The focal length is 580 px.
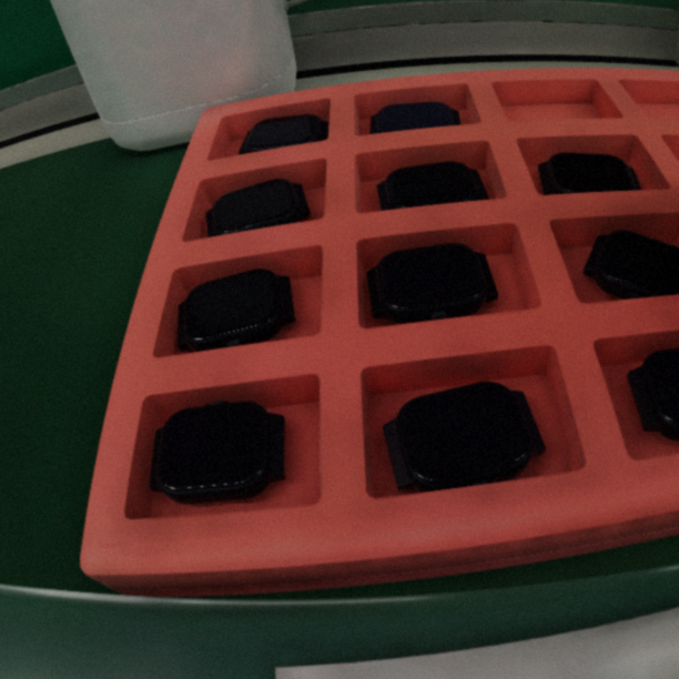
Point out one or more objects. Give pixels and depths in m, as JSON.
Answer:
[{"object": "black watch", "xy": [456, 423], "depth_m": 0.225}]

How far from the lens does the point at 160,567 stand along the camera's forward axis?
20.0 cm

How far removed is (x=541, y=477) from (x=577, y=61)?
0.437 metres

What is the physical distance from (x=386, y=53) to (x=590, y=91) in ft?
0.665

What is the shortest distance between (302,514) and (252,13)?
1.123 ft

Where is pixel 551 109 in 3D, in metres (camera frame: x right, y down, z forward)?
(0.151, -0.173, 0.385)

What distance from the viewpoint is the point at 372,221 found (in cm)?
29.7

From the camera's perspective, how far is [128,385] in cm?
25.7

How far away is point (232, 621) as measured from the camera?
0.673ft

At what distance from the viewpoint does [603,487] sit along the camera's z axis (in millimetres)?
189

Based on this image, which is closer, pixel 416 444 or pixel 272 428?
pixel 416 444

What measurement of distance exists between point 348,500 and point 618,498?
9.8 centimetres

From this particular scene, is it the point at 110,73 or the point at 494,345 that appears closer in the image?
the point at 494,345

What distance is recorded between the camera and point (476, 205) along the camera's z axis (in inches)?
11.51

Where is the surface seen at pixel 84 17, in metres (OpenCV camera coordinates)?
(-0.188, -0.229, 0.347)

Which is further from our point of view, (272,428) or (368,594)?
(272,428)

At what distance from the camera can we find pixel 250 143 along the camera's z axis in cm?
38.1

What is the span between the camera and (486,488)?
0.649ft
